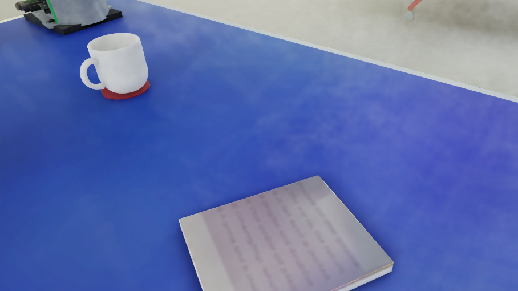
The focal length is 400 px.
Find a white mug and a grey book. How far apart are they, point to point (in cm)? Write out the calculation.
White mug: pixel (116, 66), depth ≈ 70.0 cm
Grey book: pixel (235, 250), depth ≈ 43.9 cm
Gap across the image ≈ 36.4 cm
Depth gap = 70.0 - 43.9 = 26.1 cm
Distance = √(gap across the image² + depth gap²) = √(36.4² + 26.1²) = 44.8 cm
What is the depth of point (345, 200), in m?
0.519
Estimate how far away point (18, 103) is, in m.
0.733
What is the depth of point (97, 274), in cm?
43.4
